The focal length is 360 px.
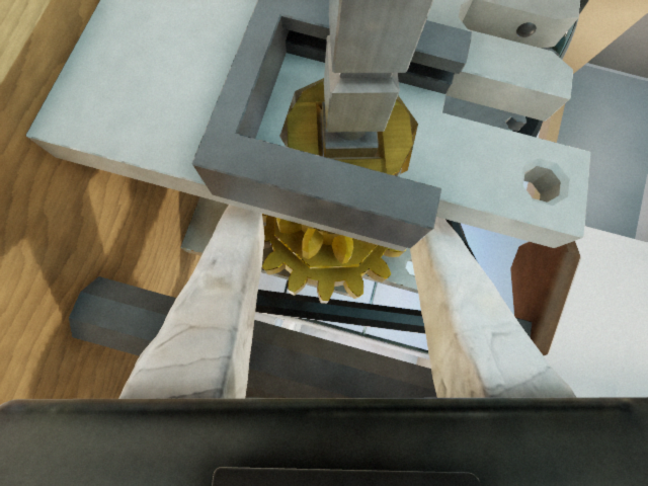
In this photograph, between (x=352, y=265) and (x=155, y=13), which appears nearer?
(x=155, y=13)

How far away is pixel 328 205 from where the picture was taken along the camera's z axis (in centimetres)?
6.8

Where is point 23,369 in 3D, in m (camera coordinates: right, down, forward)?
(-0.080, 0.034, 0.097)

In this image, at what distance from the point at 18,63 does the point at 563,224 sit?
0.392 feet

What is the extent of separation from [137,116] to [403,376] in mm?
101

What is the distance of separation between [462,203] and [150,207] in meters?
0.114

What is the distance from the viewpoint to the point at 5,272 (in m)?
0.083

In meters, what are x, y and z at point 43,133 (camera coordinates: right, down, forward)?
(-0.062, -0.024, 0.079)

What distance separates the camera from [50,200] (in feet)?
0.297

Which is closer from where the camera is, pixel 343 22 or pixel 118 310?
pixel 343 22

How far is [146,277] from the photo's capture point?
0.495 feet

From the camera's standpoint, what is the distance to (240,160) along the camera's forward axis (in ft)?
0.220

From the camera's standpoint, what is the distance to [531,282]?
204 mm

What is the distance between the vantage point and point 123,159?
0.079m

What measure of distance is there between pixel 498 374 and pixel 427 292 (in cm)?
3.3

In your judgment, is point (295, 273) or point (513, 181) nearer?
point (513, 181)

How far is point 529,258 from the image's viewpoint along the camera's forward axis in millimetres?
212
